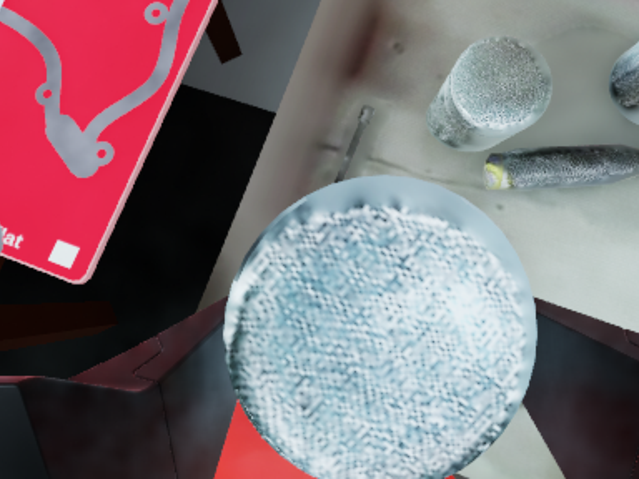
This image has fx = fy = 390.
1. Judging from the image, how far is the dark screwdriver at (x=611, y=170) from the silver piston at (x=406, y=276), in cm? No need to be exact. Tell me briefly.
Close to 25 centimeters.
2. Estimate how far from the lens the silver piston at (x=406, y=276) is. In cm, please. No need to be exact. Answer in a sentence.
It's about 7 centimeters away.
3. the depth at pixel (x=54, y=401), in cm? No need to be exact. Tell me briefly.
Close to 4 centimeters.
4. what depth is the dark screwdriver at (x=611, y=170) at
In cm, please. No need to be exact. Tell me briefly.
25 centimeters.
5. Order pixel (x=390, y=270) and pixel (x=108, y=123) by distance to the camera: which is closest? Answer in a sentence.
Pixel (x=390, y=270) sits closer.
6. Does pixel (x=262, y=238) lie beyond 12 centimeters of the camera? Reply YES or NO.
NO
